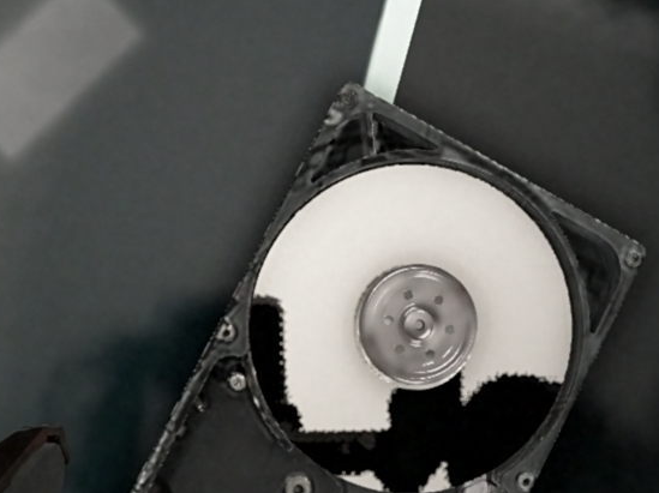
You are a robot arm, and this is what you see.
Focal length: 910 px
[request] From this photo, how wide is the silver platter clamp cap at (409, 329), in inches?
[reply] 0.9 inches
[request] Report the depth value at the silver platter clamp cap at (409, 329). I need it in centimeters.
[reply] 17.5 centimeters
